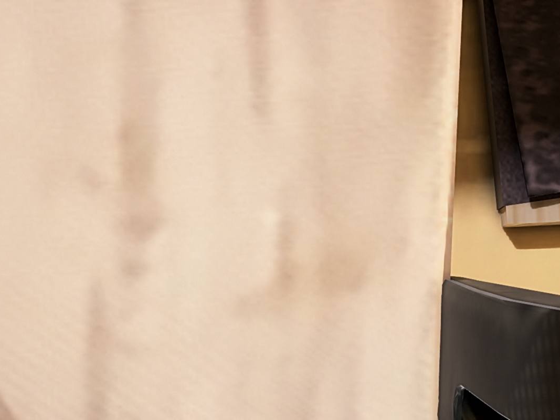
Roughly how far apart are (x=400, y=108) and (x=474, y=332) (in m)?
0.025

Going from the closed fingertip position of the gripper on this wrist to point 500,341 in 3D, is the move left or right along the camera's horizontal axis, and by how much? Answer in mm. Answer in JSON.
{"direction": "right", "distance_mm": 28}

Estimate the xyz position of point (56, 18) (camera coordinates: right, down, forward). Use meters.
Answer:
(-0.023, -0.020, 0.083)

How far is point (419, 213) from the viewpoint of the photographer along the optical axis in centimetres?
8.5

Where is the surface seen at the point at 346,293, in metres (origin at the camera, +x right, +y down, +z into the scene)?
(0.007, 0.009, 0.087)

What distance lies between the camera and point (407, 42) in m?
0.083

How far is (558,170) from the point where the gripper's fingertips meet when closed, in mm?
285

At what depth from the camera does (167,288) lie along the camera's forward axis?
8.7 centimetres

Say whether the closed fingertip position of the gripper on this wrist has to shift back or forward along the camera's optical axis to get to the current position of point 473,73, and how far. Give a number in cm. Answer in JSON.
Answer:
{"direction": "forward", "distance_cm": 27.5}

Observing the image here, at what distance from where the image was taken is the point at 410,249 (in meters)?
0.086

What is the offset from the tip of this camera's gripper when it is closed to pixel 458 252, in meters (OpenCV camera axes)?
(0.090, 0.005, 0.262)

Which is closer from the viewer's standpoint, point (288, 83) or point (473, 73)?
point (288, 83)

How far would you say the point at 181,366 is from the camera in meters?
0.088

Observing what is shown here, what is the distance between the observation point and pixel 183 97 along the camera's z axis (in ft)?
0.275

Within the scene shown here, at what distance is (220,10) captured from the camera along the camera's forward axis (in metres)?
0.082

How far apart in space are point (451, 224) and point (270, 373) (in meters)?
0.026

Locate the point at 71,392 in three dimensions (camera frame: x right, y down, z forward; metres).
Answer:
(-0.023, 0.020, 0.088)

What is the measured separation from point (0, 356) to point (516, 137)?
0.986 feet

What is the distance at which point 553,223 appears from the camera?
13.85 inches

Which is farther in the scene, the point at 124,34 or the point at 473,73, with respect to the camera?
the point at 473,73

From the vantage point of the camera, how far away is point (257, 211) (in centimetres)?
8.5

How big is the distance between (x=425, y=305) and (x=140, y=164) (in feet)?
0.113
